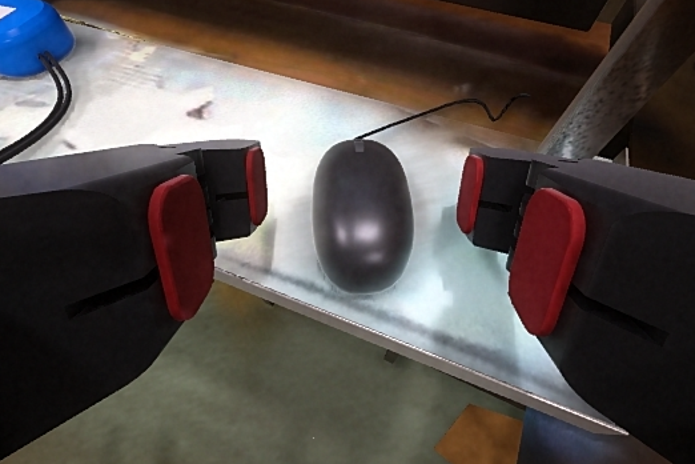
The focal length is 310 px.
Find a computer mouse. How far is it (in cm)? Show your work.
Location: (368, 174)
Edges: (311, 216), (414, 216)
Apparent size = 414 − 311 = 103 px
Actual size ≈ 5.5 cm
Depth = focal length × actual size / apparent size = 310 × 5.5 / 103 = 16.6 cm
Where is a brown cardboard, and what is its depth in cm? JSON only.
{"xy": [485, 438], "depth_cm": 95.9}
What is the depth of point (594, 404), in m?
0.062
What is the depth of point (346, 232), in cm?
15.1
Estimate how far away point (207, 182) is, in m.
0.121
